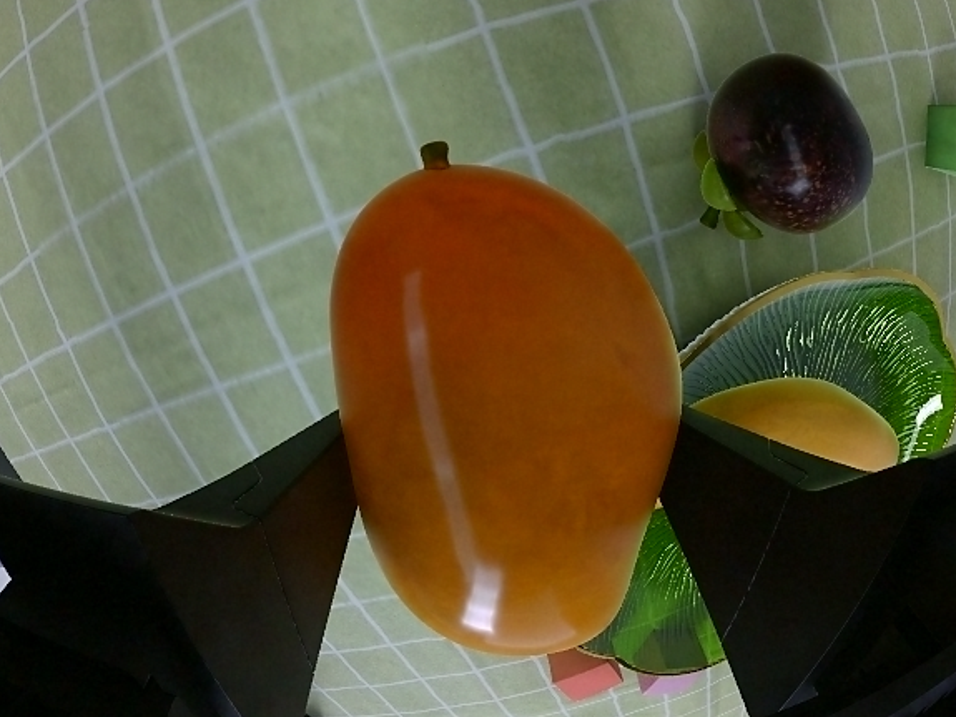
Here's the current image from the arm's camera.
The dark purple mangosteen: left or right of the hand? right
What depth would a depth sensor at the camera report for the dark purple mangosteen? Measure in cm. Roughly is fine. ~12 cm
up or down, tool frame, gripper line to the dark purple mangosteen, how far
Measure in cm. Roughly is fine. 7 cm up
